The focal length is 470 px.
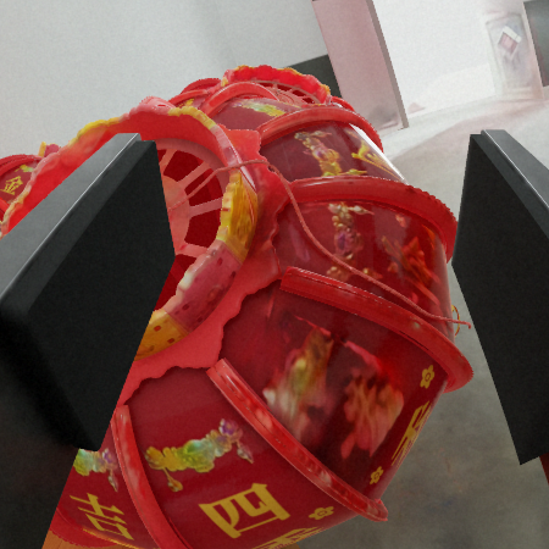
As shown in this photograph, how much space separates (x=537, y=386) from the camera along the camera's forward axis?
44mm

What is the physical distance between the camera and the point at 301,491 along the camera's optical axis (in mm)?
342

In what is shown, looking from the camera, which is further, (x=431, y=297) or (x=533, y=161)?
(x=431, y=297)

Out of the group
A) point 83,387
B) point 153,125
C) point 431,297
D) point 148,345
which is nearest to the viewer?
point 83,387

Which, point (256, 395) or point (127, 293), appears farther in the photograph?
point (256, 395)

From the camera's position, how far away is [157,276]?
0.243 ft

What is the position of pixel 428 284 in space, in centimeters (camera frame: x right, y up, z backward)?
(13.8, -1.2, -41.3)

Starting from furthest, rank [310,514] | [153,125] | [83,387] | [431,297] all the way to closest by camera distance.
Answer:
[153,125], [431,297], [310,514], [83,387]

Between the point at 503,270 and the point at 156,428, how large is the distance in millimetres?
330

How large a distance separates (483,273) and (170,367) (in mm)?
309

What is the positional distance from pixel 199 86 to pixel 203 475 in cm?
104.1

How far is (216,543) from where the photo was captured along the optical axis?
0.356 m

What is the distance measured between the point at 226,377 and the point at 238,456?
0.206ft

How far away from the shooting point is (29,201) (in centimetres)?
44.3

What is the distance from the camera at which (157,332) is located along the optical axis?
0.328m

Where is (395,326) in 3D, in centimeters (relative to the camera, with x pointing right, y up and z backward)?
(9.3, -4.2, -35.9)

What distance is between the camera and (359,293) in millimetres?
347

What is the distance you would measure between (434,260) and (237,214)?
0.667 feet

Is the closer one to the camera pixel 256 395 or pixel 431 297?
pixel 256 395

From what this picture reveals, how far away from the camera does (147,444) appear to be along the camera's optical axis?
1.113 feet

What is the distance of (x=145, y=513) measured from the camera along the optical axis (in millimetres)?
325

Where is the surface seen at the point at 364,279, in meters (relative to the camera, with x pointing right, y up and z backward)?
(0.070, -0.005, -0.369)

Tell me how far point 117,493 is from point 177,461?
0.222 feet
